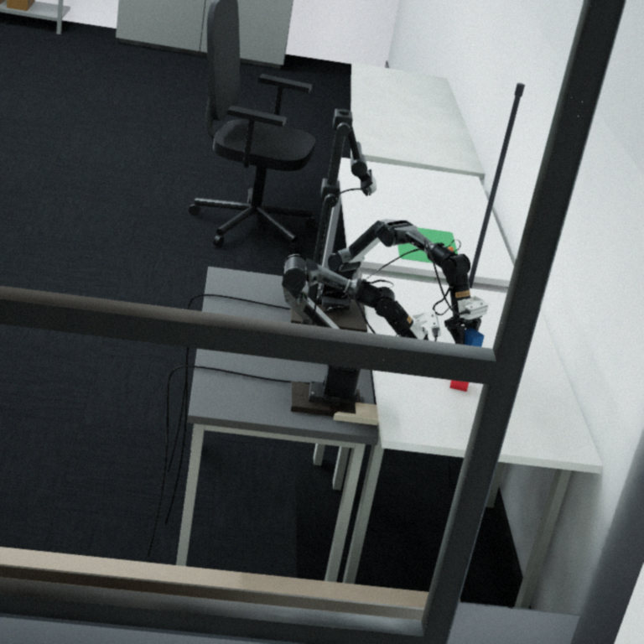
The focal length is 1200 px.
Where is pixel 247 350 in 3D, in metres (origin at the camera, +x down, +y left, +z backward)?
(0.060, 0.159, -2.571)

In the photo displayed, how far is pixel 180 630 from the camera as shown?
2.939m

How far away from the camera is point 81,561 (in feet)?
10.194

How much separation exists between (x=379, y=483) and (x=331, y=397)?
3.484ft

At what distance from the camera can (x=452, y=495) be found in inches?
167.61

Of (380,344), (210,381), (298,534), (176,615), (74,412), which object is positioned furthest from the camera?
(74,412)

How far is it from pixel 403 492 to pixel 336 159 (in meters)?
1.434

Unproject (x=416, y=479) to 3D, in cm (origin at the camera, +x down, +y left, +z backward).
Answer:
(56.6, -34.0, -430.9)

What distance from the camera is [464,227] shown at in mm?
4516

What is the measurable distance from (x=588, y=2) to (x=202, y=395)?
60.38 inches

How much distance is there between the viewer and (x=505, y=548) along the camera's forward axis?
13.160 feet

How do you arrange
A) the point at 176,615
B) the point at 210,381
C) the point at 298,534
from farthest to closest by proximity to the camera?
the point at 298,534
the point at 210,381
the point at 176,615

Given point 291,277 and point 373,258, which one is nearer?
point 291,277

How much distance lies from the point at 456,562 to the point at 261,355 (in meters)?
0.736

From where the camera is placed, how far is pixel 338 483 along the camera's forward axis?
13.647 ft

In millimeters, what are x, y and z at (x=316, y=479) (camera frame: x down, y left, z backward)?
(553, 19, -4211)

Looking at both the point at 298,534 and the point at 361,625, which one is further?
the point at 298,534

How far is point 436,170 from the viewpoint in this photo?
201.29 inches

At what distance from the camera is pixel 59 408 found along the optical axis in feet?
14.241

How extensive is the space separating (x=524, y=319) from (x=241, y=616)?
1.033 meters

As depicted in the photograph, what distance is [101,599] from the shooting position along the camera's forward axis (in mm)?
2907

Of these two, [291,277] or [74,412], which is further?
[74,412]

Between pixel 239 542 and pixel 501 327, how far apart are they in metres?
1.560
